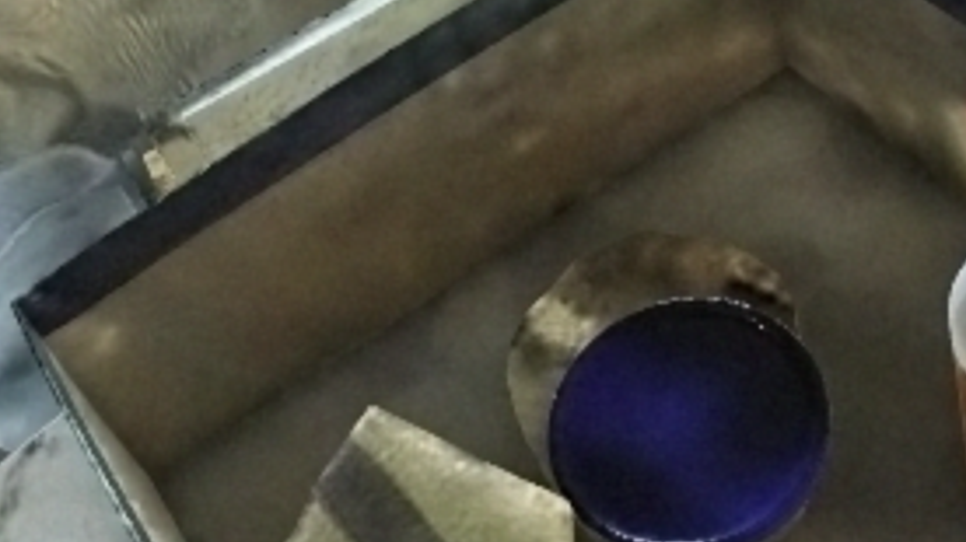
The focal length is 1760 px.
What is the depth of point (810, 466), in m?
0.511
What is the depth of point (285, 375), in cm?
67.4
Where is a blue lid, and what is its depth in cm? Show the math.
Location: (726, 438)
Edge pixels: (550, 430), (832, 430)
Apparent size = 832 - 550 = 282 px
Physical size ≈ 8.6 cm
Depth = focal length × physical size / apparent size = 1760 × 8.6 / 282 = 53.7 cm
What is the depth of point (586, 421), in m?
0.550
